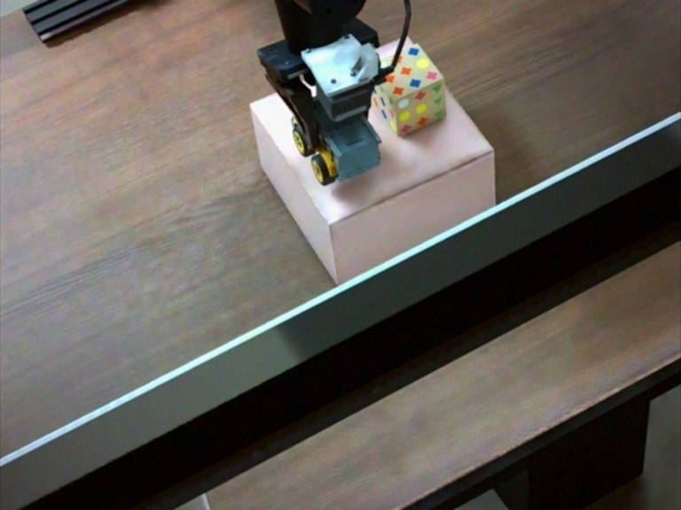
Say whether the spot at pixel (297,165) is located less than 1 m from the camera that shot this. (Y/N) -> N
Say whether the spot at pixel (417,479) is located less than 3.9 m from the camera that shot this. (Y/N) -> Y
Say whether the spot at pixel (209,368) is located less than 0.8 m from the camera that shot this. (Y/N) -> N
